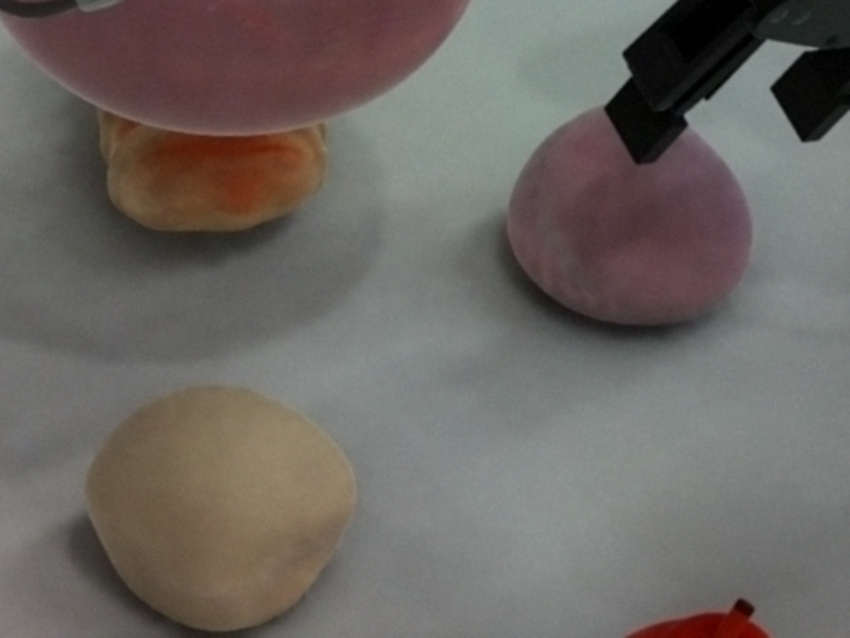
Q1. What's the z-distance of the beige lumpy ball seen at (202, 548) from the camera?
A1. It's 101.4 cm away.

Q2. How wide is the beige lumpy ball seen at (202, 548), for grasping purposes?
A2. roughly 6.3 cm

